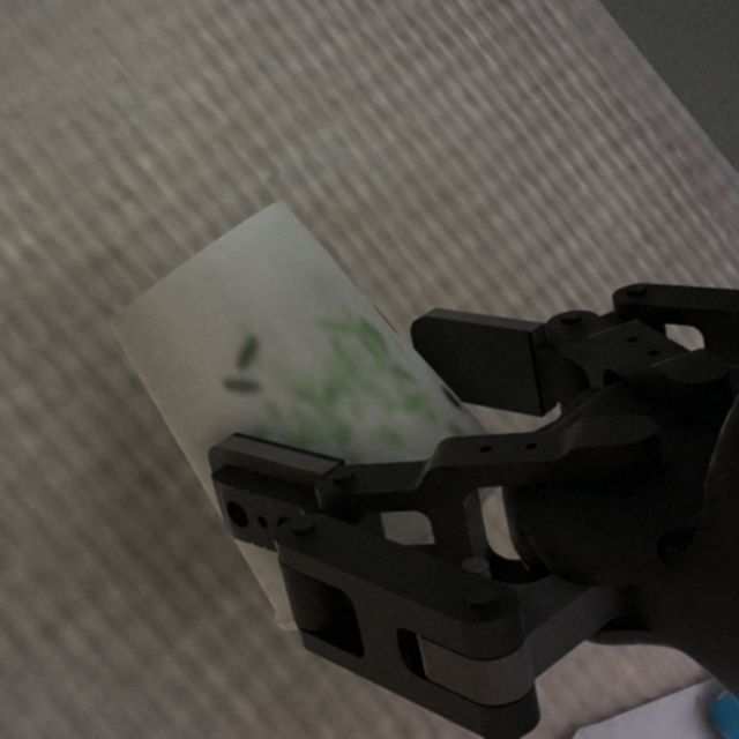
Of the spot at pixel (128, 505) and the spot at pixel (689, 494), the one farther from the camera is the spot at pixel (128, 505).
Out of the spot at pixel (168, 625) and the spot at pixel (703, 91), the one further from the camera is the spot at pixel (703, 91).
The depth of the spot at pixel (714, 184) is 59.1 centimeters.
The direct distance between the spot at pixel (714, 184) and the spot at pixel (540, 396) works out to 26.3 centimeters.
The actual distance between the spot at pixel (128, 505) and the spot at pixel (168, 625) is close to 3.4 centimeters.
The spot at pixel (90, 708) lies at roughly 38.1 centimeters from the camera.
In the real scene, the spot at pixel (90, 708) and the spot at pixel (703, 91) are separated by 157.8 centimeters, point to point.
